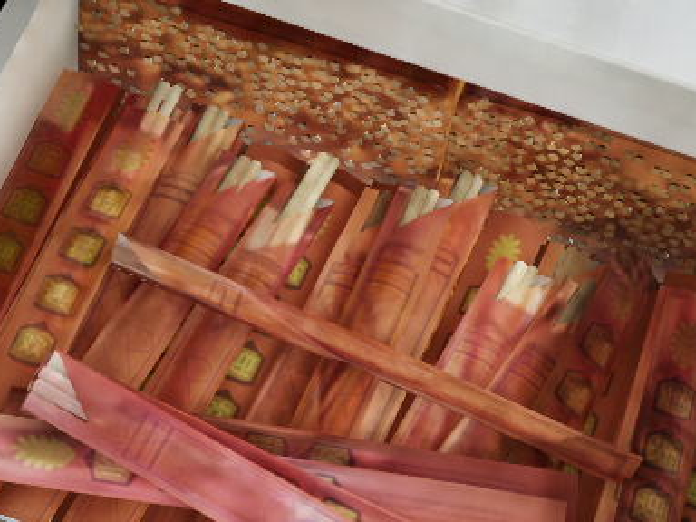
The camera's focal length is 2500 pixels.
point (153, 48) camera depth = 106.1cm
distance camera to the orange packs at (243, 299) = 97.7cm
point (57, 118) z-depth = 104.8cm
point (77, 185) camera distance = 103.1cm
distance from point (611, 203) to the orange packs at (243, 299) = 16.9cm
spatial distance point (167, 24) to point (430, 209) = 13.5cm
